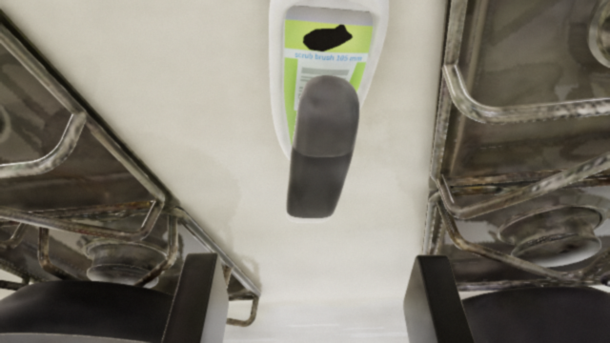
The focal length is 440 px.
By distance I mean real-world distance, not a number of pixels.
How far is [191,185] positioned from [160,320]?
110 mm

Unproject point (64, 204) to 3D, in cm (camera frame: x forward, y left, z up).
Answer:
(31.9, 17.5, -2.4)

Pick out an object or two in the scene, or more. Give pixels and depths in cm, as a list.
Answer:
- white green brush (304,48): 14.7 cm
- burner grate (462,103): 17.3 cm
- burner cap (564,251): 34.1 cm

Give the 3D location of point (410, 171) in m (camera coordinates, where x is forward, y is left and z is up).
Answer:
(0.272, -0.066, 0.000)

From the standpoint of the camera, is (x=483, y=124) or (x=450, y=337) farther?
(x=483, y=124)

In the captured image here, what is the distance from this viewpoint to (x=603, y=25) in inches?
7.42

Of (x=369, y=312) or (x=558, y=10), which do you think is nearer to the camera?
(x=558, y=10)

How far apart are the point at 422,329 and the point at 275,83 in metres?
0.102

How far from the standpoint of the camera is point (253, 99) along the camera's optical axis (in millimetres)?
216

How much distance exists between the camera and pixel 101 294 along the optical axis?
31.9cm

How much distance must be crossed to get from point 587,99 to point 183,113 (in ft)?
0.589

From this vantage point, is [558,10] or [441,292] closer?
[441,292]

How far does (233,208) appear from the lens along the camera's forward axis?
31.6cm

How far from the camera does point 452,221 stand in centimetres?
27.4

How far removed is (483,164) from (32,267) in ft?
1.407

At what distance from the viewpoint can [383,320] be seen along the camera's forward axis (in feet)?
1.714

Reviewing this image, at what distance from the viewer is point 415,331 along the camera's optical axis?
98 mm

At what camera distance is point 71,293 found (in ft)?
1.033
